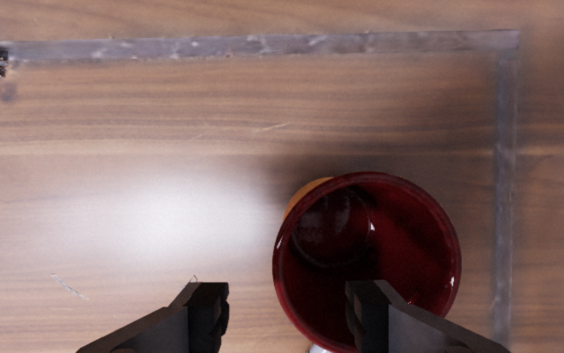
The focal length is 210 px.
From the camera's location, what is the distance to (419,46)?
0.578 ft

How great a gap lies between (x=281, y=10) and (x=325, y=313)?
22.6 centimetres

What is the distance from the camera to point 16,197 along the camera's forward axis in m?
0.180

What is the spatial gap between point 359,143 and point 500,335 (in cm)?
21.0

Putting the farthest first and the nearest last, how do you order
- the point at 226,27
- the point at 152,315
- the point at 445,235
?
the point at 226,27, the point at 445,235, the point at 152,315

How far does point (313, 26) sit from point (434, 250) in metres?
0.185

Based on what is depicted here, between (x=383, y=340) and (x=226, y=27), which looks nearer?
(x=383, y=340)

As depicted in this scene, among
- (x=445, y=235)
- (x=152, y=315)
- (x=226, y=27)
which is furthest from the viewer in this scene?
(x=226, y=27)

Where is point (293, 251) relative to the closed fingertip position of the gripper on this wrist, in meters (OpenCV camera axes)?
(0.008, 0.015, 0.091)

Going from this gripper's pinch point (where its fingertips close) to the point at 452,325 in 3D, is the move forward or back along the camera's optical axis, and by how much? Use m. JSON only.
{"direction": "back", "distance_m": 0.030}

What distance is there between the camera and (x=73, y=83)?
17.7 centimetres

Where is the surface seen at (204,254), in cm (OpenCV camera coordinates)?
(-6.7, 6.7, 18.2)

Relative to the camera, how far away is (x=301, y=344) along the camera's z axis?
0.185 metres

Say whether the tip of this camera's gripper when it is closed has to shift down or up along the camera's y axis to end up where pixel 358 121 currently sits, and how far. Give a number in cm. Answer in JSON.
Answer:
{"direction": "up", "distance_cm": 9.5}

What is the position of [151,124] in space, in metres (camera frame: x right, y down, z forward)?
(-0.111, -0.044, 0.178)

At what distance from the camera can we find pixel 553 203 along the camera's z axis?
181 mm

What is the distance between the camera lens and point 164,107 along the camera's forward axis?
17.8 cm

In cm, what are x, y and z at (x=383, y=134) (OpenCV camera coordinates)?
(8.6, -3.6, 17.9)

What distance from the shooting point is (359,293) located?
0.071 metres

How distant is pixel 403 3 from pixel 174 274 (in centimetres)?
29.9

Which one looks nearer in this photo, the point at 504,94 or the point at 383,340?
the point at 383,340

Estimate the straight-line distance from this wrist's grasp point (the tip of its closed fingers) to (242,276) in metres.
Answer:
0.112

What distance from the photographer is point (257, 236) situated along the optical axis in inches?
7.15

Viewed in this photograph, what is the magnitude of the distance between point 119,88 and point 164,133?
0.053 metres

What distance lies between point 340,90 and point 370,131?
43mm

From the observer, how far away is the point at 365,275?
0.525 ft
